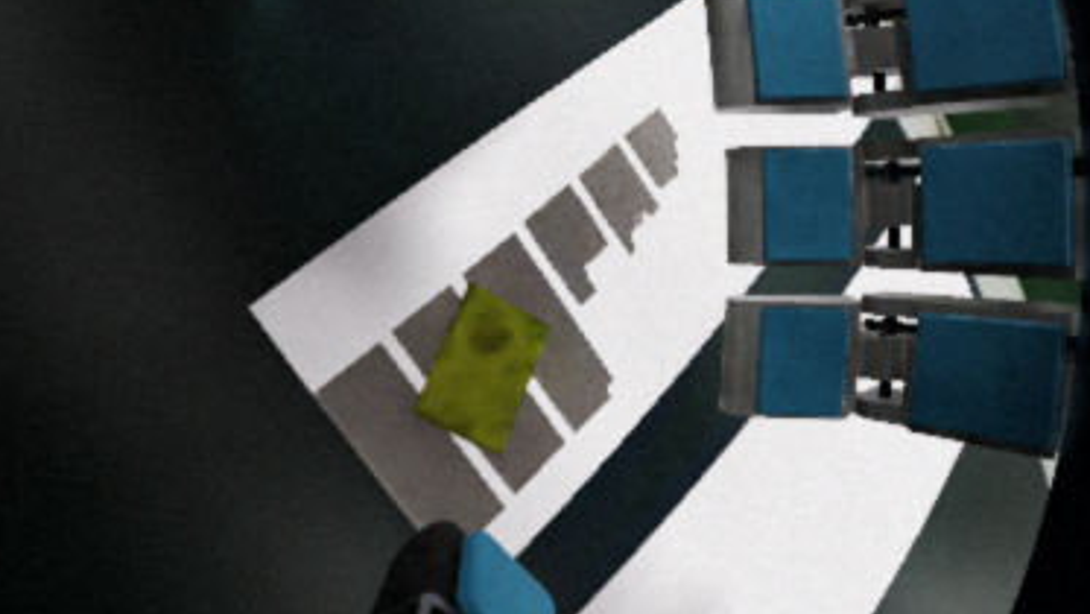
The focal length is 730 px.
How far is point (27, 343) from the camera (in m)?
0.14
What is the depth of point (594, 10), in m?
0.23
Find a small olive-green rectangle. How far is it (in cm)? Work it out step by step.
Position in the image: (501, 361)
Edge pixels: (454, 435), (513, 304)
Apparent size = √((513 − 454)² + (435 − 304)²) = 144 px
True size ≈ 3.7 cm
Depth = focal length × true size ÷ apparent size = 730 × 3.7 ÷ 144 = 18.8 cm
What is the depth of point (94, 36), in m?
0.16
